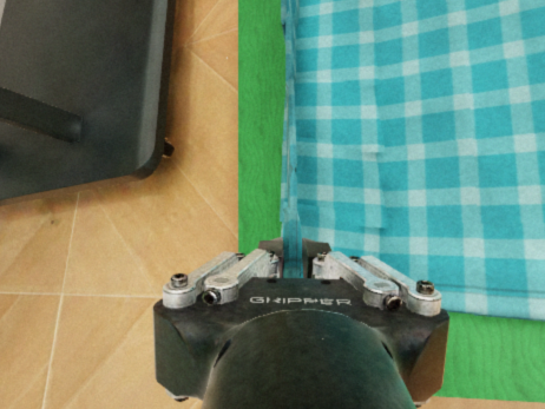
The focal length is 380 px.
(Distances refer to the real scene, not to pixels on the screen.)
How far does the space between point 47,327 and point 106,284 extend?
0.447 ft

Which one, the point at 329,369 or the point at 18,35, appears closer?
the point at 329,369

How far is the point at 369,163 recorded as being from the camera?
0.33m

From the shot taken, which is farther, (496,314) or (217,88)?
(217,88)

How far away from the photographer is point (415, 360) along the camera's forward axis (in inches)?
4.11

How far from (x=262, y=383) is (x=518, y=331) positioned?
26.3 cm

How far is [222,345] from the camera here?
97 mm

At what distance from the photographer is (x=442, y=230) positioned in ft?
0.95

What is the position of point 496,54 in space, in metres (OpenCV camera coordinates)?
(0.183, -0.123, 0.301)

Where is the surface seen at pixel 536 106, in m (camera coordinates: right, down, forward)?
(0.201, -0.075, 0.280)

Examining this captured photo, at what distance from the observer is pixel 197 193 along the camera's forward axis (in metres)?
0.54

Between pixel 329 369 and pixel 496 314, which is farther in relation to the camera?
pixel 496 314

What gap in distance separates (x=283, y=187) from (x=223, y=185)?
0.22 meters

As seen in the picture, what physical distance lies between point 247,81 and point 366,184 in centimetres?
19.2

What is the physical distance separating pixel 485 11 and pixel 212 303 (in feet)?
1.12

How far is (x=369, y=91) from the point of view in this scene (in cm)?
34.4

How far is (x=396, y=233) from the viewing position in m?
0.31

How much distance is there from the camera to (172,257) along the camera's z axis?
0.53 m

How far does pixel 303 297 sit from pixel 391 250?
0.20 metres

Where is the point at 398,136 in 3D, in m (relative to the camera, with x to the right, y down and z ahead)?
(0.109, -0.060, 0.324)

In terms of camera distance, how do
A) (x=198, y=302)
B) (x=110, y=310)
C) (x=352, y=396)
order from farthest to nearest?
(x=110, y=310) > (x=198, y=302) > (x=352, y=396)

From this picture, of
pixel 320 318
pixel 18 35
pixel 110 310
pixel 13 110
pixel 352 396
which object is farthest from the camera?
pixel 18 35

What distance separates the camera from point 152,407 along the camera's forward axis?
49.1 cm
